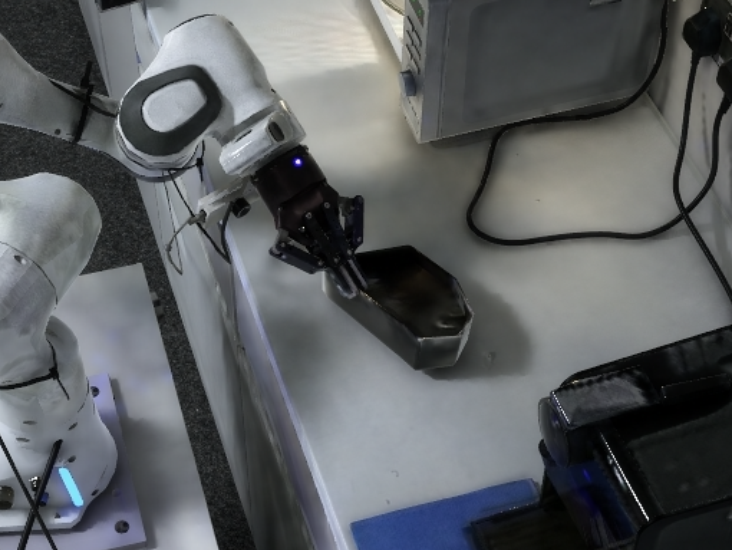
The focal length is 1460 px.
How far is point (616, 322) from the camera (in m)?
1.66
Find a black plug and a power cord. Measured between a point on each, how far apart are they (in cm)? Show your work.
Black plug: pixel (701, 35), depth ≈ 164.7 cm
Power cord: pixel (678, 201), depth ≈ 171.2 cm
Offset across the image ≈ 18.3 cm
Depth offset = 171.2 - 164.7 = 6.5 cm
Straight-line distance = √(offset across the image² + depth offset²) = √(18.3² + 6.5²) = 19.4 cm
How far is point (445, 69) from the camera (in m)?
1.73
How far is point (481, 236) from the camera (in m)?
1.73
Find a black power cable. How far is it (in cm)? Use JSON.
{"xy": [602, 234], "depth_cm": 173.0}
